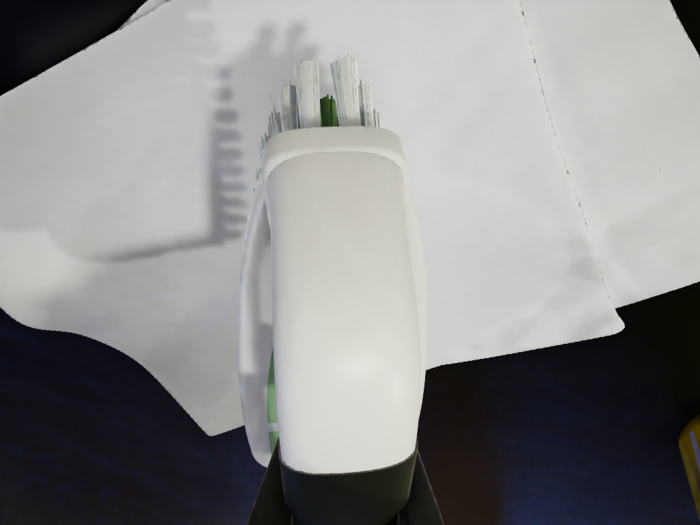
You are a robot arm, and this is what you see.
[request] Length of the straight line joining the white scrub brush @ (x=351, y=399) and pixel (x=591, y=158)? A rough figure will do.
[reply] about 5 inches
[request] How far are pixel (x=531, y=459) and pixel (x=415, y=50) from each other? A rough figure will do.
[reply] about 10 inches
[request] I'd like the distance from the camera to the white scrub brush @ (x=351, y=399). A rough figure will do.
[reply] about 4 inches
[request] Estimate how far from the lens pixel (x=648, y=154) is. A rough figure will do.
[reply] about 8 inches
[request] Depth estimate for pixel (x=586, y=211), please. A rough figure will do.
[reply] about 8 inches
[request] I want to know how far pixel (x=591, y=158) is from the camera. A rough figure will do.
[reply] about 8 inches
